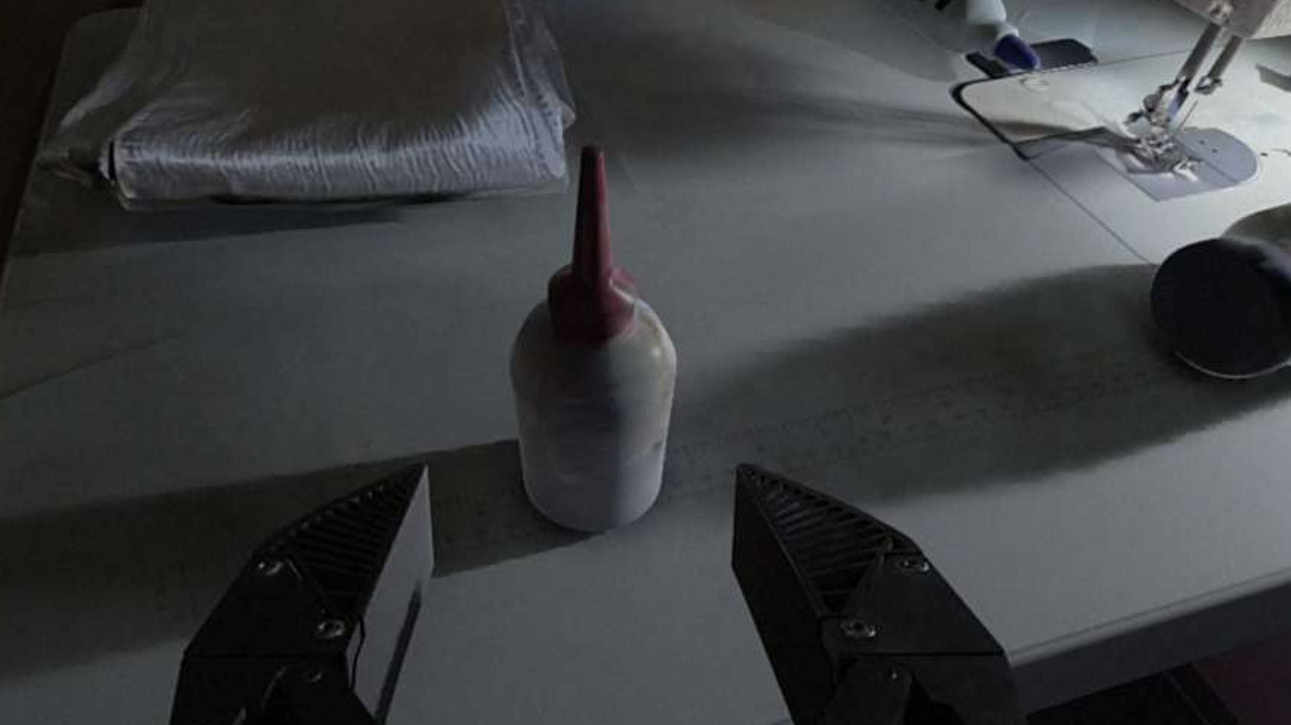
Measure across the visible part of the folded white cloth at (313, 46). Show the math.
Real span ~ 22.8 cm
Edges: (127, 43), (558, 52)
Span in pixels = sqrt((558 - 127)**2 + (52 - 43)**2) = 431 px
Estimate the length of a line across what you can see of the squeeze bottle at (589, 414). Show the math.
Real span ~ 4.5 cm
Edges: (516, 414), (669, 414)
Span in pixels = 669 - 516 = 153 px
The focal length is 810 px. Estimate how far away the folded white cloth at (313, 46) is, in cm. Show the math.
Distance from the camera = focal length * real span / span in pixels = 810 * 22.8 / 431 = 42.8 cm
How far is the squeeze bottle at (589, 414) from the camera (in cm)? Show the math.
Distance from the camera = focal length * real span / span in pixels = 810 * 4.5 / 153 = 23.8 cm
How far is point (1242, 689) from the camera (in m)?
1.002
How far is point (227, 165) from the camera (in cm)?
33.2
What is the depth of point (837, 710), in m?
0.106
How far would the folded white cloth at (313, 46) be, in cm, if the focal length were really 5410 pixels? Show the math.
Distance from the camera = focal length * real span / span in pixels = 5410 * 22.8 / 431 = 286.2 cm
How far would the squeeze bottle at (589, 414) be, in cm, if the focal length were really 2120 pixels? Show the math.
Distance from the camera = focal length * real span / span in pixels = 2120 * 4.5 / 153 = 62.4 cm
